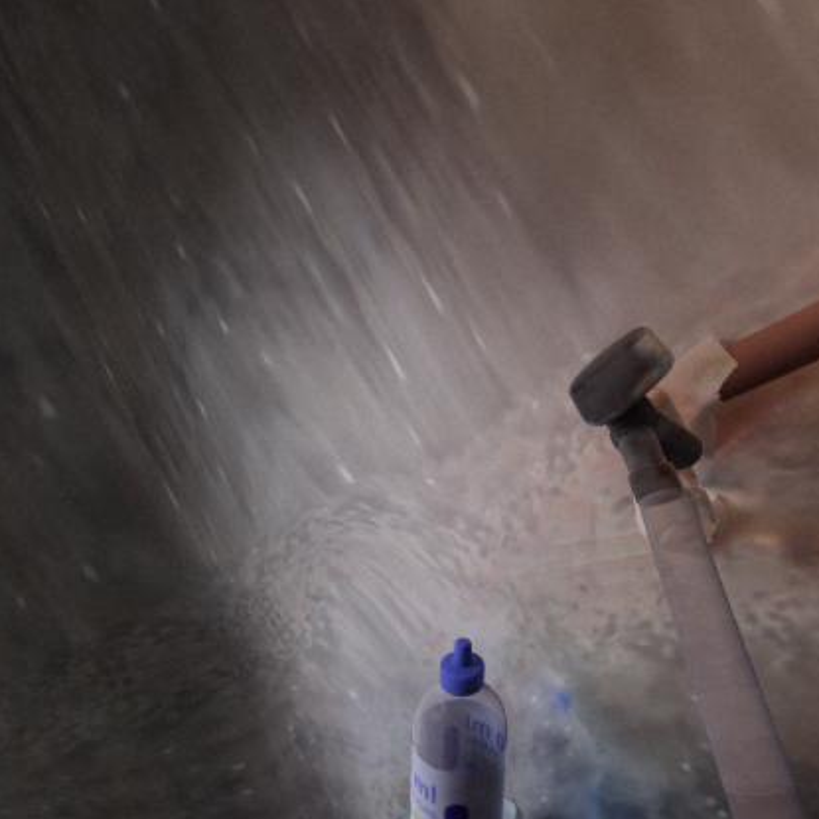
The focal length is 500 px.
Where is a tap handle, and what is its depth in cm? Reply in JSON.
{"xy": [614, 395], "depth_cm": 17.5}
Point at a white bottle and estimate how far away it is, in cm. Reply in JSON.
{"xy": [464, 816], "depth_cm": 29.7}
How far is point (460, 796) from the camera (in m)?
0.293
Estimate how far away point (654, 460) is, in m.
0.178
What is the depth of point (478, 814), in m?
0.300
